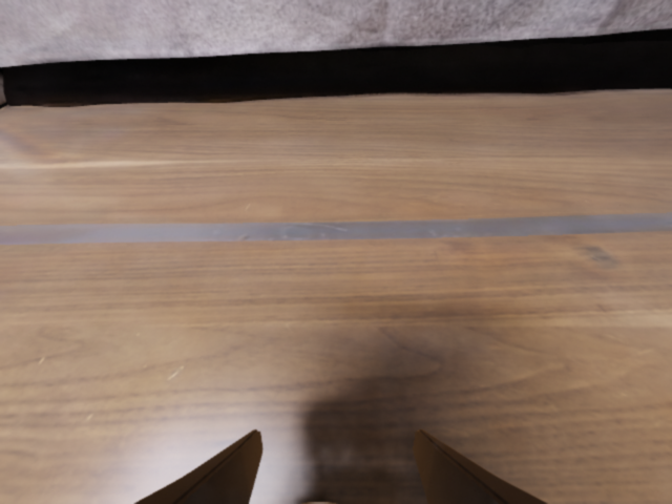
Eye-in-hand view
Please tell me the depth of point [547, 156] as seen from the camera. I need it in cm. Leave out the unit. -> 23.8
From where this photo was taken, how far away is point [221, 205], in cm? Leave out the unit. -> 20.3
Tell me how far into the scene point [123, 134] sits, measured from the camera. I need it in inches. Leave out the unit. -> 10.7
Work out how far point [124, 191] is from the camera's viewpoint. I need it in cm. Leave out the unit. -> 21.5
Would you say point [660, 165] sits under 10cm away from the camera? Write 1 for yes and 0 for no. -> 0
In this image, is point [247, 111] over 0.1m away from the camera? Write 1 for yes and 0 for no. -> 1
